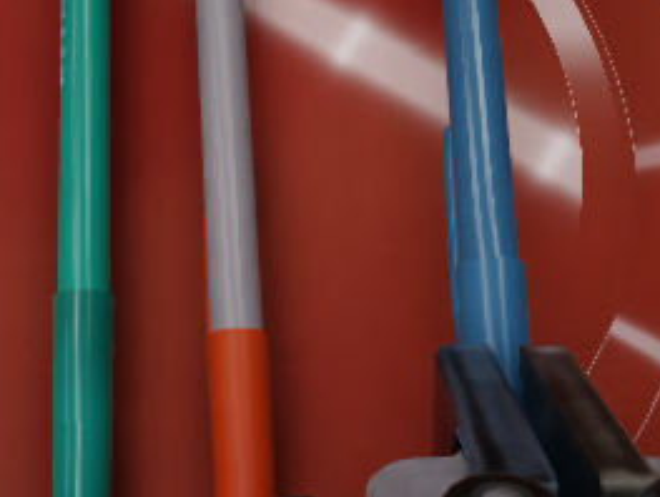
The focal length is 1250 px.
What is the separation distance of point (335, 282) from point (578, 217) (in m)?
0.043

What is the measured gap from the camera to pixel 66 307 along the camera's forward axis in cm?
18.9

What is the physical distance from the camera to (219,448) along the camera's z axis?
0.616 feet

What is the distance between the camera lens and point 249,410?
18.8cm

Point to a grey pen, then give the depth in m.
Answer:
(214, 8), 0.210 m

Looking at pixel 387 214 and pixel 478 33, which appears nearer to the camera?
pixel 478 33

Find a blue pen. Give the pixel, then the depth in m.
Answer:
[480,84], 0.176 m

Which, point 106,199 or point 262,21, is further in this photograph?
point 262,21

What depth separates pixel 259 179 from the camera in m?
0.212

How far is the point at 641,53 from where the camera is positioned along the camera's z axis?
22.1 centimetres

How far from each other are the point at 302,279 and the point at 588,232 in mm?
49

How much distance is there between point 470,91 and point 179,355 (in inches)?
2.53

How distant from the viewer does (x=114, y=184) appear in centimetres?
20.9

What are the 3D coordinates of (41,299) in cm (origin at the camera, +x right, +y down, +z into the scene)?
(-4.7, 0.8, 20.2)

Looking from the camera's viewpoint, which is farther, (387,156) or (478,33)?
(387,156)

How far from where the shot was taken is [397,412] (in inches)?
7.97

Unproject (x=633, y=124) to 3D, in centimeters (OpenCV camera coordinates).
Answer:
(5.2, -2.1, 22.0)

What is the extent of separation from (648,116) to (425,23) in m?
0.042

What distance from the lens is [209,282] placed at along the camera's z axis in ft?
0.648
